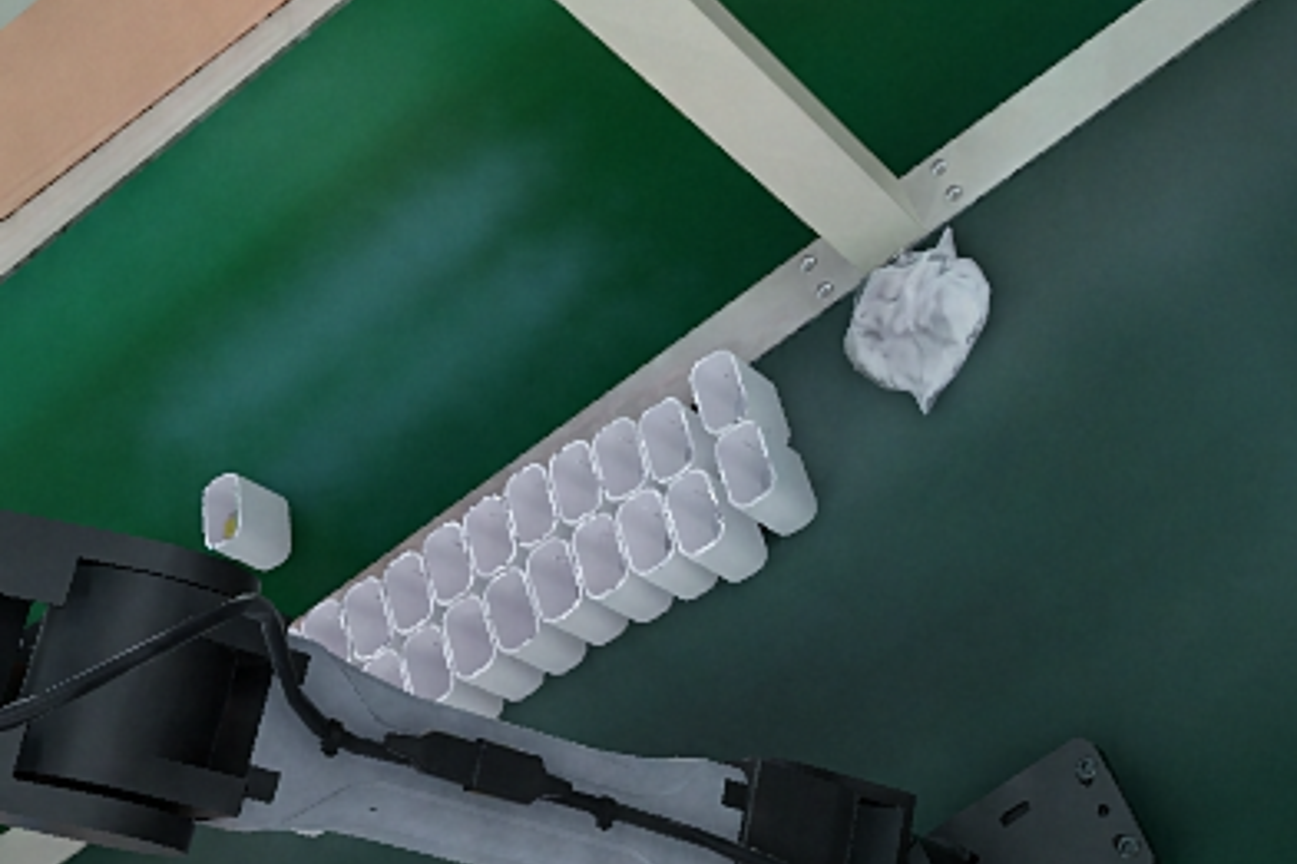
**Question:** In the real world, how wide is the white plastic case at 256,528?
**Answer:** 2.2 in

**Question:** Checking: how far is the white plastic case at 256,528 from my camera right now?
**Answer:** 46.6 in

